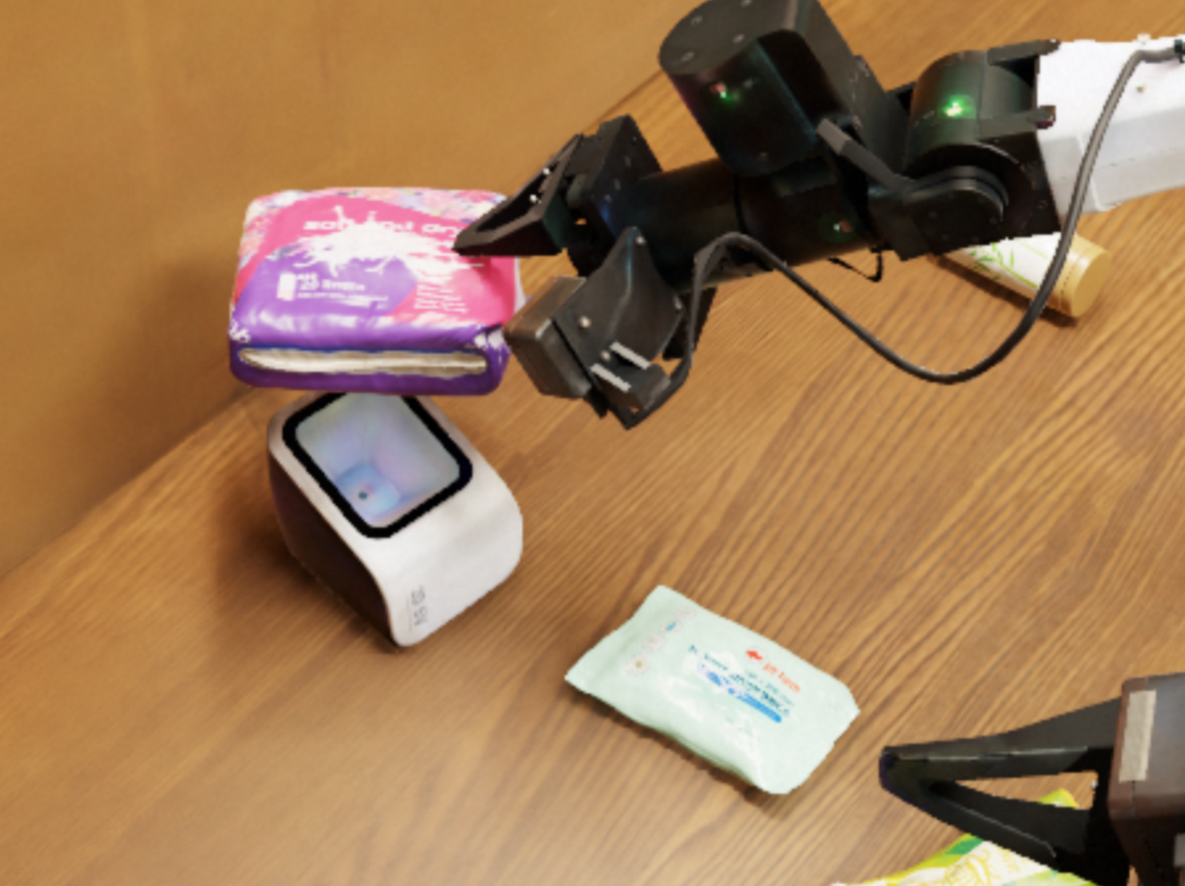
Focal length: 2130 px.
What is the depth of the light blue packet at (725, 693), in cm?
111.7
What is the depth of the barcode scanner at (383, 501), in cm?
110.4
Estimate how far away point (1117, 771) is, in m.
0.50
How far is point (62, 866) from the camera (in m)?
0.99
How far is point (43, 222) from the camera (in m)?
1.02
